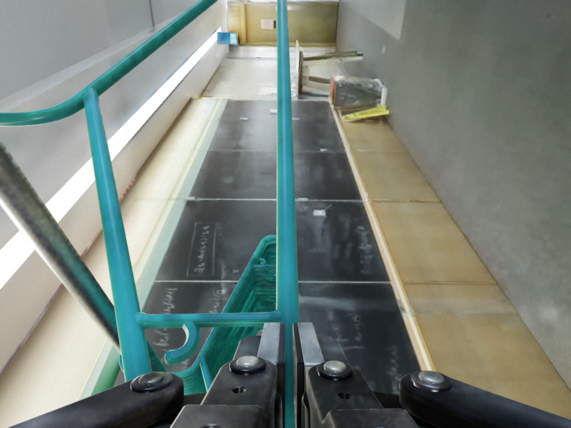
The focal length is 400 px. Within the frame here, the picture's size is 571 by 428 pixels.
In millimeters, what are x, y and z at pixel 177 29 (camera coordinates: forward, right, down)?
(292, -80, -136)

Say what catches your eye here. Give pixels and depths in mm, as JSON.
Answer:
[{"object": "metal clothing rack", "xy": [33, 220], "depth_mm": 306}, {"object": "green hanger", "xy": [139, 354], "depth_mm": 128}]

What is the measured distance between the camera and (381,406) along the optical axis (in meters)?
0.068

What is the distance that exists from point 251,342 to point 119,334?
0.050 metres

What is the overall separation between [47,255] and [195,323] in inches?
10.34

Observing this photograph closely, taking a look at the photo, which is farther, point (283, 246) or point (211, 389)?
point (283, 246)

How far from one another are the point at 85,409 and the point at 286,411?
0.065 m

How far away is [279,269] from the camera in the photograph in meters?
0.150

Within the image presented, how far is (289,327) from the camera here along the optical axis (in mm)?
134

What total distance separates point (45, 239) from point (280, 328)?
0.285 metres

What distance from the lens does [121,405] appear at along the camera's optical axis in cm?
6.8

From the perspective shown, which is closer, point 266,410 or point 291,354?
point 266,410

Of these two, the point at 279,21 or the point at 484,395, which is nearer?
the point at 484,395

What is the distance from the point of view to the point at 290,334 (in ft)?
0.433

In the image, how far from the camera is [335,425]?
54mm

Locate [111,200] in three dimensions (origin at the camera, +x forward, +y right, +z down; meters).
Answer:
(0.174, -0.076, -0.006)

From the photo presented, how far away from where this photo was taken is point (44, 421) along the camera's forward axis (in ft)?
0.208

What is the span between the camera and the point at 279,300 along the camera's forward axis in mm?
142
